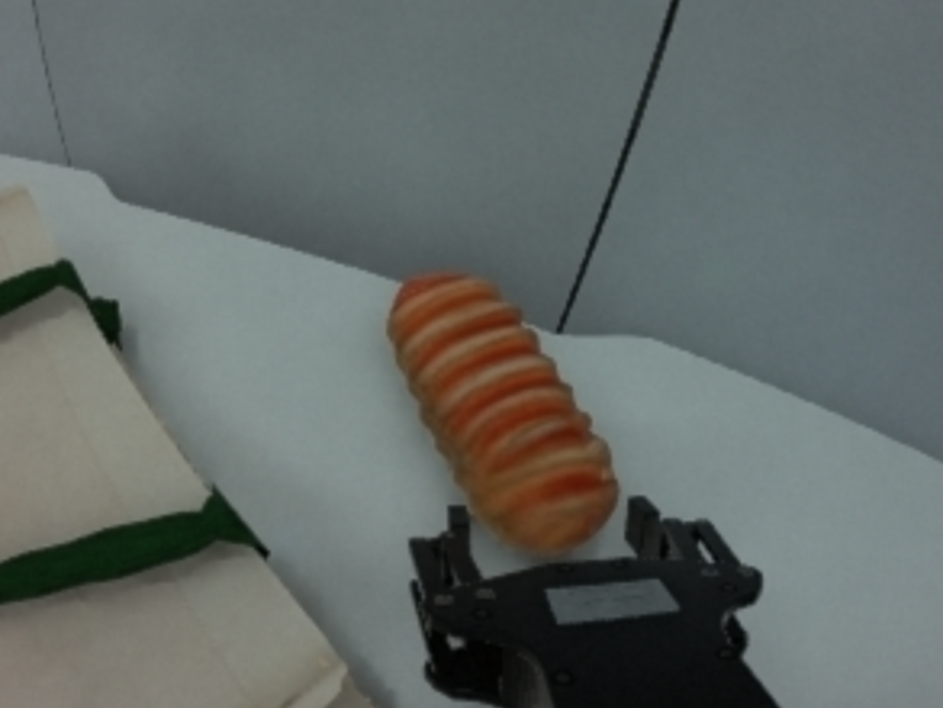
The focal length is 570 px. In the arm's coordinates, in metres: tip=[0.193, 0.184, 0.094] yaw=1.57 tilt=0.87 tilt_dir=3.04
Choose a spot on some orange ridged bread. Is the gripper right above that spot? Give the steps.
Orange ridged bread: pixel (506, 397)
Going straight down, the gripper lands at: (542, 532)
Gap right in the picture: about -0.011 m
Gap up in the picture: about 0.055 m
Picture right, in the arm's axes = (cos(yaw), sin(yaw)) = (cos(1.57), sin(1.57)) = (0.001, 1.000)
Picture up, in the arm's axes = (-sin(yaw), cos(yaw)) = (-1.000, 0.001)
Move = gap right * picture right + gap up * picture up = -0.011 * (0.001, 1.000) + 0.055 * (-1.000, 0.001) = (-0.055, -0.011) m
New position = tip + move = (0.193, 0.184) + (-0.055, -0.011) = (0.138, 0.173) m
Length of the move = sqrt((-0.055)^2 + (-0.011)^2) = 0.056 m
Lined up (within 0.02 m)? 0.056 >= 0.02, so no
